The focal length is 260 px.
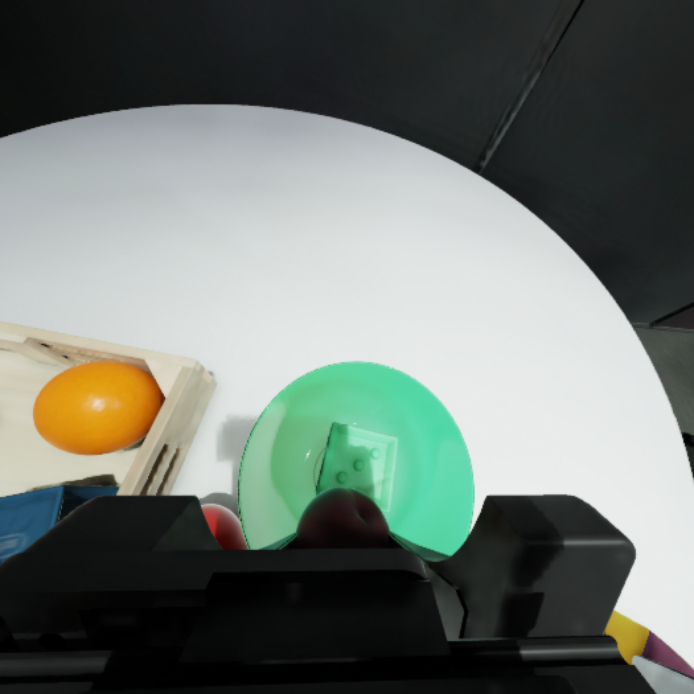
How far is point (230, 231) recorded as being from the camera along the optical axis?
0.372m

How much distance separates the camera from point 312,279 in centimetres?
34.8

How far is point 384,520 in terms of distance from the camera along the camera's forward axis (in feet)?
0.432

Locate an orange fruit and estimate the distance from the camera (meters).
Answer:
[120,407], 0.181 meters

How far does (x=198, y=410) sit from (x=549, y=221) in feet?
3.964

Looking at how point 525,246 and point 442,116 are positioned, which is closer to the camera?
point 525,246

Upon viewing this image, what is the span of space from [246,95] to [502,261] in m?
0.762

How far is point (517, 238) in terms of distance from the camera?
0.459 m

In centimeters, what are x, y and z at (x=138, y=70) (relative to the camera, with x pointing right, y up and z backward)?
(-49.2, 65.3, -68.6)

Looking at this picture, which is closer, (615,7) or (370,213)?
(370,213)

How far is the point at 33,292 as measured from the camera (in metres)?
0.289

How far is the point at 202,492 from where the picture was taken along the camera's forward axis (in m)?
0.213

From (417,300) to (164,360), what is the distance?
29.0 centimetres

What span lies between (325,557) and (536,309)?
453 millimetres

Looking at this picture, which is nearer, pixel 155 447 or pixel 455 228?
pixel 155 447

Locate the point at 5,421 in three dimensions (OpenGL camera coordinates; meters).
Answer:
(-0.277, -0.063, -0.220)

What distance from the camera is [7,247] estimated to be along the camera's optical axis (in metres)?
0.313

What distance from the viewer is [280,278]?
0.342 m
